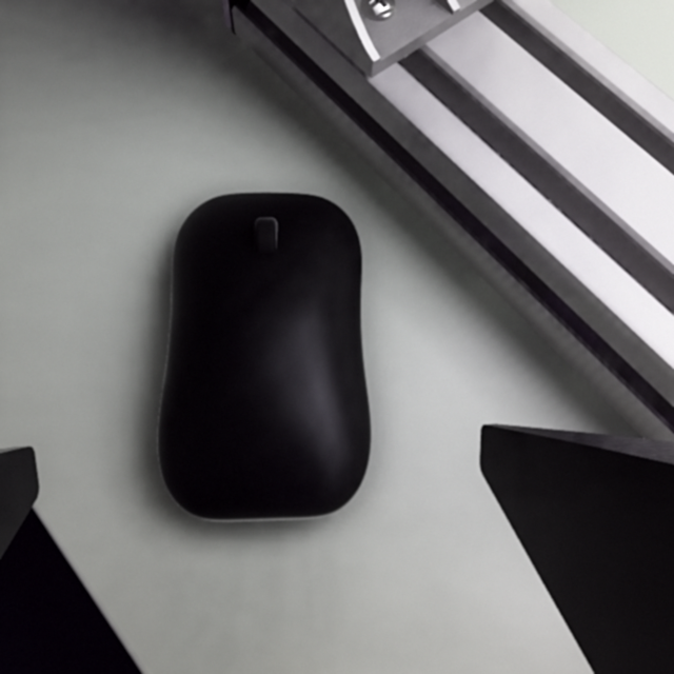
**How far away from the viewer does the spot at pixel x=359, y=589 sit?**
6.9 inches

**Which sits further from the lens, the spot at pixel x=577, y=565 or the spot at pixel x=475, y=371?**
the spot at pixel x=475, y=371

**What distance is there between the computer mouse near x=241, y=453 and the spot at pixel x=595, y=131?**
6.1 inches

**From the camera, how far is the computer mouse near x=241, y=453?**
6.2 inches

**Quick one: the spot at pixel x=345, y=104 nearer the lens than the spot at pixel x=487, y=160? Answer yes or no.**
no

